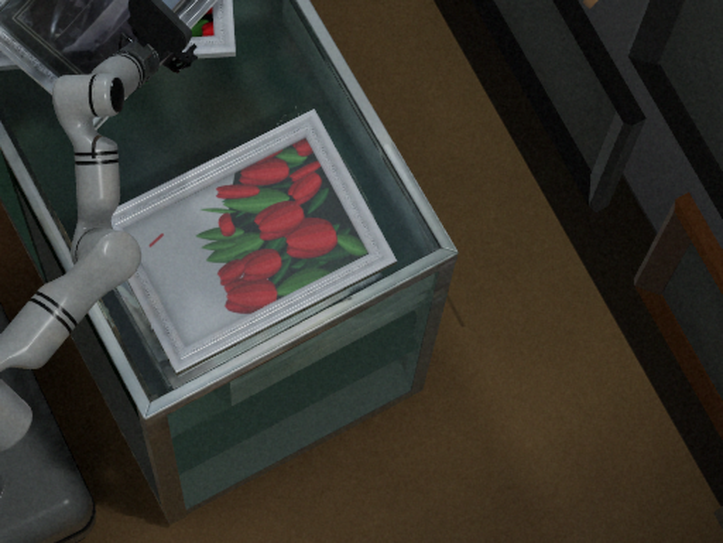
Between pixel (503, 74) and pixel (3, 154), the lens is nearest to pixel (3, 154).
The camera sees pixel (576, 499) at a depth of 5.12 meters.
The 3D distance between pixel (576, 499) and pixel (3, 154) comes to 1.41 meters.
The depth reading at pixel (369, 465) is 5.13 meters.
